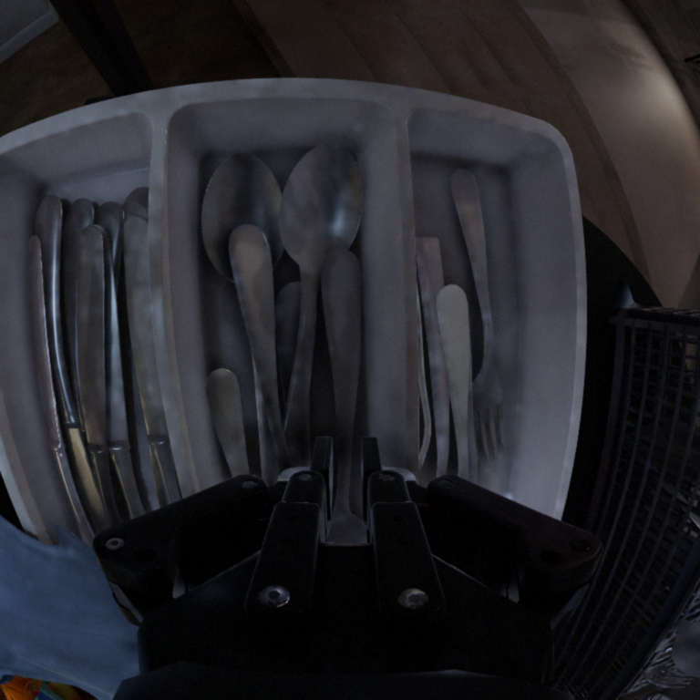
the fork at (457, 347) from gripper fingertips - 0.08 meters
fingertip distance (the spoon at (347, 365)) - 0.04 meters
vertical error from the gripper axis to pixel (333, 423), wrist view - 0.01 meters up
left or right from the gripper to pixel (538, 290) - Right
pixel (536, 166) separation from fingertips - 0.18 meters
pixel (538, 290) offset above or below gripper aim (wrist camera) - 0.08 meters up
pixel (333, 423) depth from viewpoint - 0.17 meters
